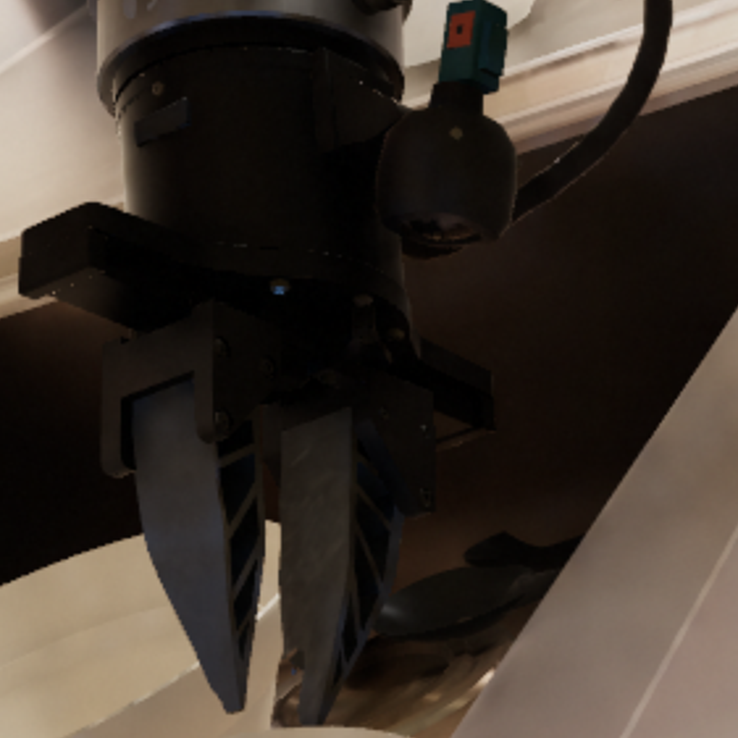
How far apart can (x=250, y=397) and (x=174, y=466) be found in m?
0.023

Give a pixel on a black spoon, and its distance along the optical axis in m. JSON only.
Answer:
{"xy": [471, 597], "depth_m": 1.150}

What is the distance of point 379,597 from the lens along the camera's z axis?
2.507 feet

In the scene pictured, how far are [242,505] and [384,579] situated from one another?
0.049 meters

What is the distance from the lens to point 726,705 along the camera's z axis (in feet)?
1.534

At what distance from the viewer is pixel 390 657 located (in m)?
1.141

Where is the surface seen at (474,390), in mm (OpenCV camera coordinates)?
(27, 5, 812)

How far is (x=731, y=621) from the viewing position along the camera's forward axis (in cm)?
50.3

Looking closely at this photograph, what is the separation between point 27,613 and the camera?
3.571ft

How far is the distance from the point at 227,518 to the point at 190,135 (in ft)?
0.313

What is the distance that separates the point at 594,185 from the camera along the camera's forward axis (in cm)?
113.1

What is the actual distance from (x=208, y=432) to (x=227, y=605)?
4.0cm

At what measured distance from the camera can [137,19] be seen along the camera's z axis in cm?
78.0

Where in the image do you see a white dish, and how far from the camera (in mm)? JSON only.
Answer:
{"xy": [32, 663], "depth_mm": 1079}

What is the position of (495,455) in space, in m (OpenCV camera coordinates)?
(0.046, 0.032, 1.179)

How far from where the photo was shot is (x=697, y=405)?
2.253 feet
